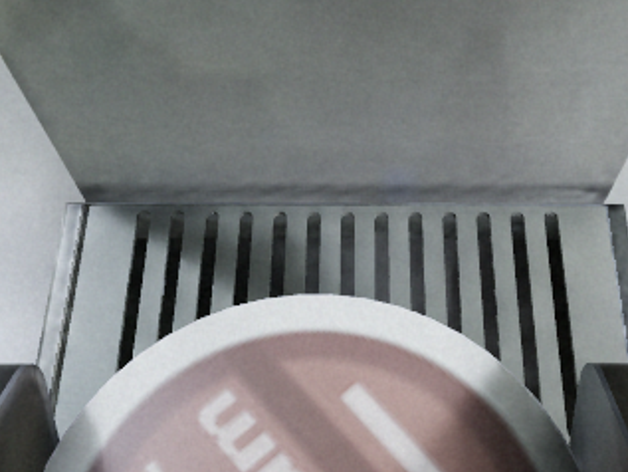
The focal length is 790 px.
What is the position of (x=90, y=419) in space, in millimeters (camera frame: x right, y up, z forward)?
(-20, -17, 72)

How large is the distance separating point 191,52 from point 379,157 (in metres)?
0.039

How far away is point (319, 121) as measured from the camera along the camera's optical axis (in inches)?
5.23

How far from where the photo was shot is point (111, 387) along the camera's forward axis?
7.4 cm

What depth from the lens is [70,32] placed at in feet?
0.385

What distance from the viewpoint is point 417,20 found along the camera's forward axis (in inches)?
4.42

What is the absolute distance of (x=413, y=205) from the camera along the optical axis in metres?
0.151

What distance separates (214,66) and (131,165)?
0.032 meters

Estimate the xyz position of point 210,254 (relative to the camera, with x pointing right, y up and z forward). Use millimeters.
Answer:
(-21, -4, 162)

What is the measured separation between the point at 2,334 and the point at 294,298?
0.119m

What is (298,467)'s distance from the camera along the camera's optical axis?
6.8cm

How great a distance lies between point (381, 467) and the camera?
0.223 ft

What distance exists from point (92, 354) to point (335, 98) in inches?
2.41

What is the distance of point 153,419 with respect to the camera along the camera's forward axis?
0.072 meters

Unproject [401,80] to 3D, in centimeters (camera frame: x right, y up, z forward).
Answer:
(1.4, 2.4, 12.3)

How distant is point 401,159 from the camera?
141mm

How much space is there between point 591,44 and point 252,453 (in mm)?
80
